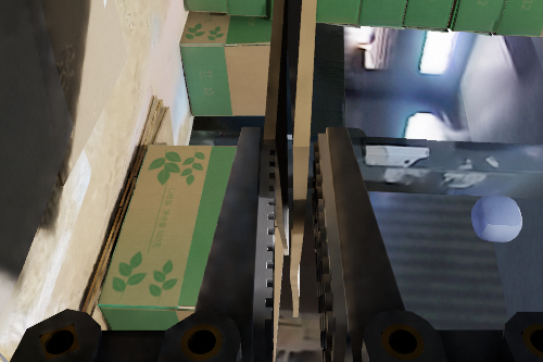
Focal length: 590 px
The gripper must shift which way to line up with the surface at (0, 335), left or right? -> Left, I think.
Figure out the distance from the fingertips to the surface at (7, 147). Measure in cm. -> About 22.2 cm straight-line.
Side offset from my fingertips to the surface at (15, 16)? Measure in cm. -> 14.2 cm left, approximately.
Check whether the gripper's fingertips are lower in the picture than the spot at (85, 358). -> No.
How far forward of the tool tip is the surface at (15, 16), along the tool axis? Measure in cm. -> The surface at (15, 16) is 17.5 cm ahead.
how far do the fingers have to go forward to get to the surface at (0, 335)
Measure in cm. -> Roughly 11.6 cm.
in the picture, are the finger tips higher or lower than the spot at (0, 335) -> In the picture, the finger tips appear higher than the spot at (0, 335).
